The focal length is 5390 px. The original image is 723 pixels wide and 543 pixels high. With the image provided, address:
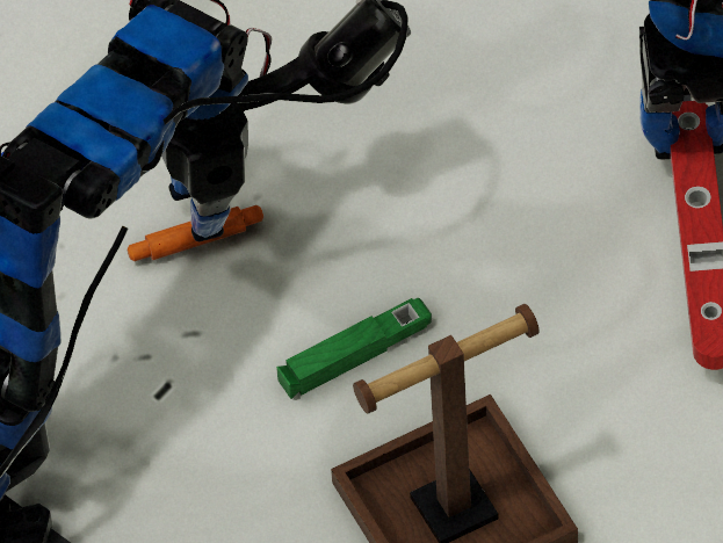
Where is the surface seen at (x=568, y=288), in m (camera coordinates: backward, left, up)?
(-3.041, -0.117, -0.009)

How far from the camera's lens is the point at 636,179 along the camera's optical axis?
121.30 inches

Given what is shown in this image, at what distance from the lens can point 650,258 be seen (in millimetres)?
3050

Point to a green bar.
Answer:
(311, 368)

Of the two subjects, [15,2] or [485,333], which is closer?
[485,333]

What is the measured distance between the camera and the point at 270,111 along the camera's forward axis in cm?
311.8

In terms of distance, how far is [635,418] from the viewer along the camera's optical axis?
299.1cm

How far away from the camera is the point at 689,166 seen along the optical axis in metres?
3.042

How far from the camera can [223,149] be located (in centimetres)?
295.1

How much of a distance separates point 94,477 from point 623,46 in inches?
16.34

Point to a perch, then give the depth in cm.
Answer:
(474, 490), 295.7 cm

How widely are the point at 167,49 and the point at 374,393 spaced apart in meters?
0.223

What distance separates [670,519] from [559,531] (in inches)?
2.54

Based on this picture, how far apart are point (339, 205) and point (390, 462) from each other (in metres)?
0.179

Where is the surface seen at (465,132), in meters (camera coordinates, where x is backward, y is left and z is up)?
(-3.104, -0.060, 0.080)

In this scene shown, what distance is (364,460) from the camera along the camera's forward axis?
2965mm

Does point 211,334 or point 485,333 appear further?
point 211,334

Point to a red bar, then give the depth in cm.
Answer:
[716, 302], 299.2 cm

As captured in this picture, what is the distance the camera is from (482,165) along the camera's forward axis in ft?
10.141
